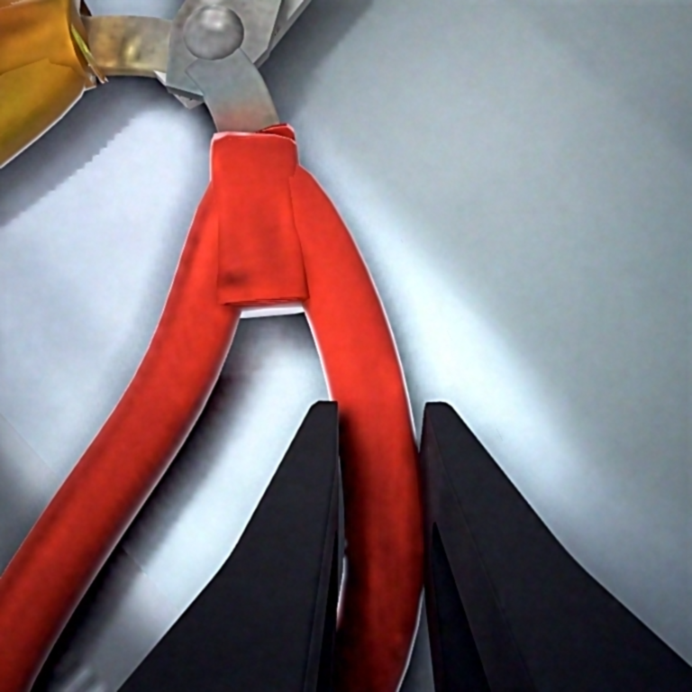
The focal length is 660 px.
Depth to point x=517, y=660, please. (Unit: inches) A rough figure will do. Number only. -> 2
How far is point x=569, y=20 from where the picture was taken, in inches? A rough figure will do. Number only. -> 4
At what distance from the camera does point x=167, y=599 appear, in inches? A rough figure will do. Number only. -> 4
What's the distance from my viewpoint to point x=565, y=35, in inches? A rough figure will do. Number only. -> 4
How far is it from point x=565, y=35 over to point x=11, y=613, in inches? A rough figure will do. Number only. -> 5
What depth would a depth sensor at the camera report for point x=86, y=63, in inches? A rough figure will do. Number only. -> 4
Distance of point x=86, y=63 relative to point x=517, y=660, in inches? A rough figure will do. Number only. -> 4
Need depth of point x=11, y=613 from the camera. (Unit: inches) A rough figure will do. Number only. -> 3
